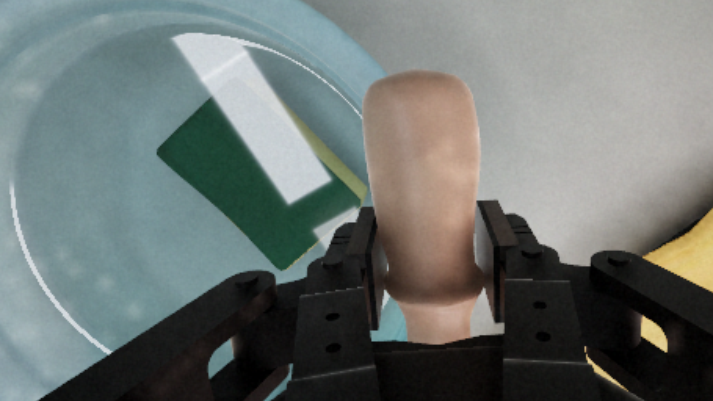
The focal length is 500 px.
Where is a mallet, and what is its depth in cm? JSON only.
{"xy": [427, 162], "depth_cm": 12.2}
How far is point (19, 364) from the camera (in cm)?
25.3
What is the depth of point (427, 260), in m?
0.13
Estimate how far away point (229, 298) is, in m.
0.10
